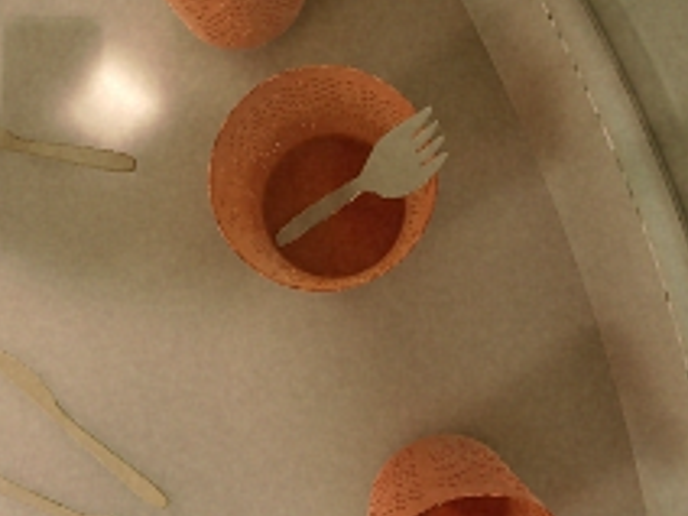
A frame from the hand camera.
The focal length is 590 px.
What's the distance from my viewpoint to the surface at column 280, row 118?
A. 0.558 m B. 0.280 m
B.
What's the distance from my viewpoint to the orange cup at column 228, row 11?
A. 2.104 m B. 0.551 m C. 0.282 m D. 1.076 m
C.
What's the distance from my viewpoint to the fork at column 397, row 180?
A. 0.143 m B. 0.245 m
B.
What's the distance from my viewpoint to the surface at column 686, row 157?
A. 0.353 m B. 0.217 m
B.
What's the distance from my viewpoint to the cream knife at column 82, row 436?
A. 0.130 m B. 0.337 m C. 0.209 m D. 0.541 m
B.
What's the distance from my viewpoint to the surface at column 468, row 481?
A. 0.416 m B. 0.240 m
B.
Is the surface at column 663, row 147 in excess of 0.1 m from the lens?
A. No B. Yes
B.
